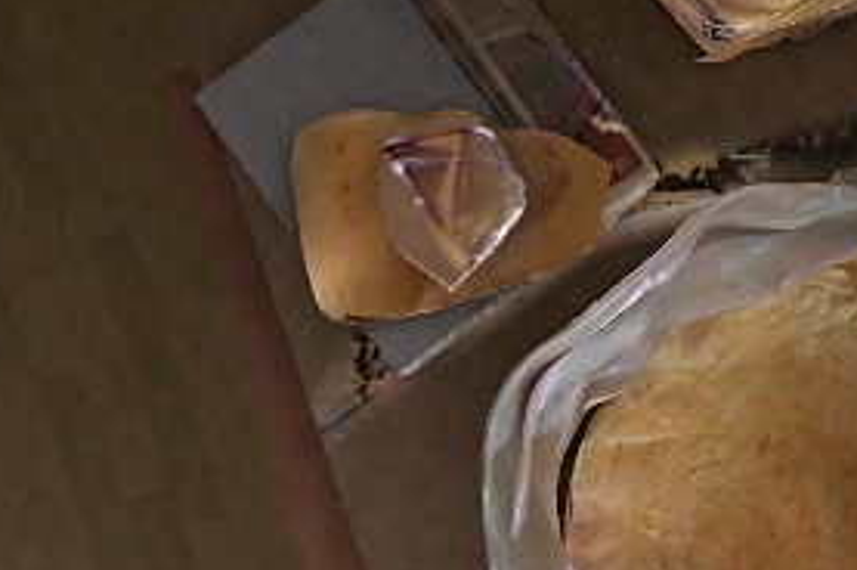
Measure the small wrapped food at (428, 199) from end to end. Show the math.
True size: about 14.1 cm
Edge pixels: (392, 238), (491, 131)
Size in the image = sqrt((491 - 392)^2 + (238 - 131)^2) = 146 px
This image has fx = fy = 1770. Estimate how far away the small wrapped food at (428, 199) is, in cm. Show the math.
Depth = focal length * true size / size in the image = 1770 * 14.1 / 146 = 170.9 cm
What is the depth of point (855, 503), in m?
1.714
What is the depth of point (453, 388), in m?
1.791
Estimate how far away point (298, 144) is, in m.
1.721
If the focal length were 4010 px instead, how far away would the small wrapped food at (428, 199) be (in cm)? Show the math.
Depth = focal length * true size / size in the image = 4010 * 14.1 / 146 = 387.3 cm
